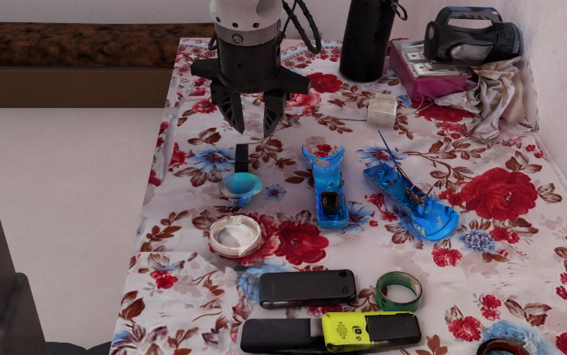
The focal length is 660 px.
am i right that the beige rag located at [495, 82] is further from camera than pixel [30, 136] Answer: Nope
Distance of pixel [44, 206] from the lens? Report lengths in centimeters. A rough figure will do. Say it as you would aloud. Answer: Two hundred nine centimetres
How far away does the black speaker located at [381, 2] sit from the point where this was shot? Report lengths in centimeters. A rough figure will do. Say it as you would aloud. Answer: One hundred five centimetres
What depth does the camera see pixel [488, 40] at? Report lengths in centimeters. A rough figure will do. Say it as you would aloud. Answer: One hundred six centimetres
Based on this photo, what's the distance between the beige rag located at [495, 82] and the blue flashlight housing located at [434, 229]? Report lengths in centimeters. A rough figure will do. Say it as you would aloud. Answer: Thirty-three centimetres
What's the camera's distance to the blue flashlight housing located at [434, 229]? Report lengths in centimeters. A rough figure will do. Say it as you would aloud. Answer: Eighty-three centimetres
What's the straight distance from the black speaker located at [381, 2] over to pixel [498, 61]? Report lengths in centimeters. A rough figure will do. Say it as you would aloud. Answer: Twenty-two centimetres
